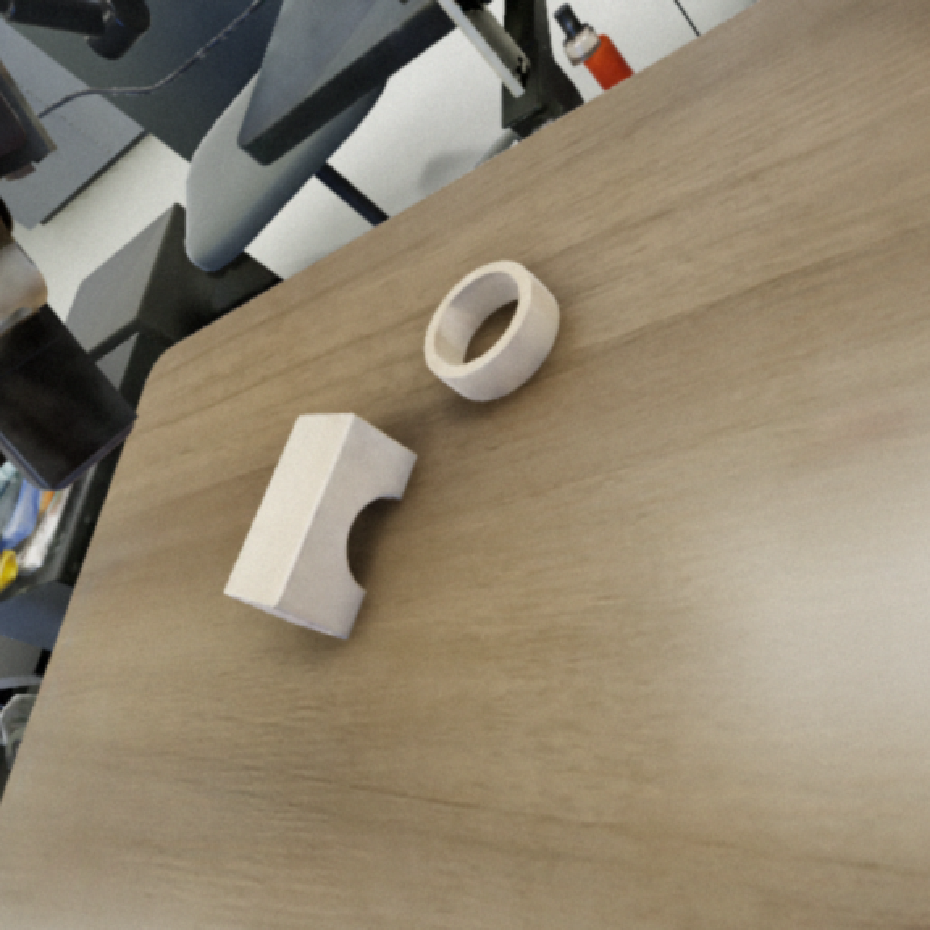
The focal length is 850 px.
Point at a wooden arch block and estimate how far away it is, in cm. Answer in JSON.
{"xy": [289, 552], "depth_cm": 24.1}
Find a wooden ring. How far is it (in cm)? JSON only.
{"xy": [496, 377], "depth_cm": 24.5}
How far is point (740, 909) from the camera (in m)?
0.149
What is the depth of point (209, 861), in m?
0.251
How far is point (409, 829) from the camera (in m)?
0.206
